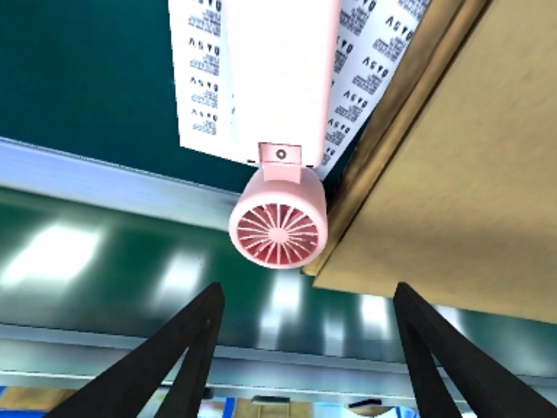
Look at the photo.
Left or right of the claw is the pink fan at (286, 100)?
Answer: Left.
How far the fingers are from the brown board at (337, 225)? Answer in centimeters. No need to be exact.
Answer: Approximately 9 cm.
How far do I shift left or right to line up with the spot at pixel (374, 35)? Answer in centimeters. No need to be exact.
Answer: Right by 3 cm.
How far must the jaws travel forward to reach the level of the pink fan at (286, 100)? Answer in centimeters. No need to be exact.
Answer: Approximately 4 cm.
